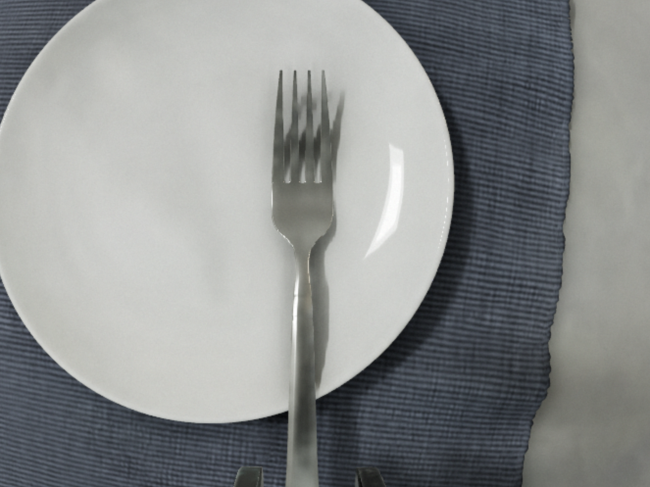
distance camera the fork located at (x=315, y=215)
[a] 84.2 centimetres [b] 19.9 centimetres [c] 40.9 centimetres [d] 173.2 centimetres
[b] 19.9 centimetres
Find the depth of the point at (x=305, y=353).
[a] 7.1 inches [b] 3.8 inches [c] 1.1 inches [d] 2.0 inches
[a] 7.1 inches
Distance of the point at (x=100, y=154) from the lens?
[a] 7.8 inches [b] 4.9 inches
[a] 7.8 inches
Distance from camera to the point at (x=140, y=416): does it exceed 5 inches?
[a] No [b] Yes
[b] Yes
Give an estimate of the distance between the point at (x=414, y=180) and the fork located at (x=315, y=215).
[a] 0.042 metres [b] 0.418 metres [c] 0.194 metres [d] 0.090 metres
[a] 0.042 metres
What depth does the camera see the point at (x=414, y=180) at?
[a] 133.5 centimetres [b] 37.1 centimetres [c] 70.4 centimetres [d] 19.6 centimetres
[d] 19.6 centimetres
